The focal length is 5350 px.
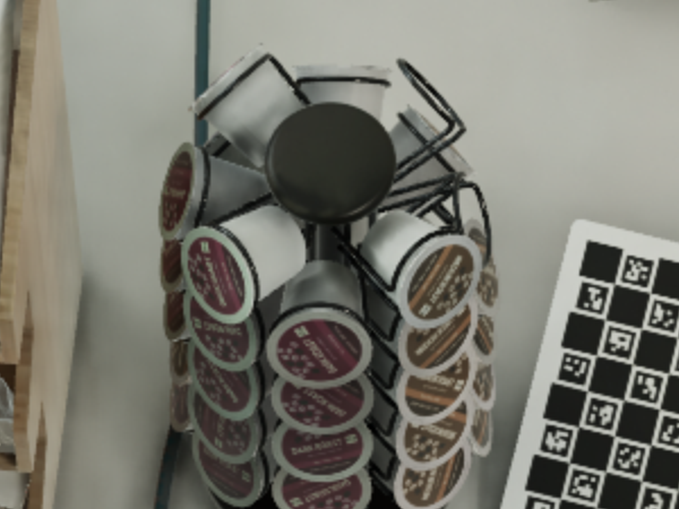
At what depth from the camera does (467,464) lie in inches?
110.47

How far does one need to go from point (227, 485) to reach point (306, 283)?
0.222 m

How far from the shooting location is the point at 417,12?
3005mm

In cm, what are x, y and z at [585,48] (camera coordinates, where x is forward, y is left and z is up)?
(299.5, -13.7, 11.5)

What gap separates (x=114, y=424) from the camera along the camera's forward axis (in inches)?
114.05

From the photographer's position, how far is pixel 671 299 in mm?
2865

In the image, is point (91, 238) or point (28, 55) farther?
point (91, 238)

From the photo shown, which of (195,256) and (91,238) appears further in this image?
(91,238)

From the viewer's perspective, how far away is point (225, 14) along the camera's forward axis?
3004mm

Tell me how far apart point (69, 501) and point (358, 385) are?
287 mm

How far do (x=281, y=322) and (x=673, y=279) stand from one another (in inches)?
13.61

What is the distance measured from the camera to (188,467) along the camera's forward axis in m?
2.886

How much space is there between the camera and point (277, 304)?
8.650ft

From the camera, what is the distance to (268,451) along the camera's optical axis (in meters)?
2.785

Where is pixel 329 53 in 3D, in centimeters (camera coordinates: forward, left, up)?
(299.4, 0.6, 11.3)

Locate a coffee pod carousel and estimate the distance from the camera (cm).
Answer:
(331, 179), 258.4 cm

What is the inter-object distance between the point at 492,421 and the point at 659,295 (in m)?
0.117

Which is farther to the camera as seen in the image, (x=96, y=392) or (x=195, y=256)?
(x=96, y=392)
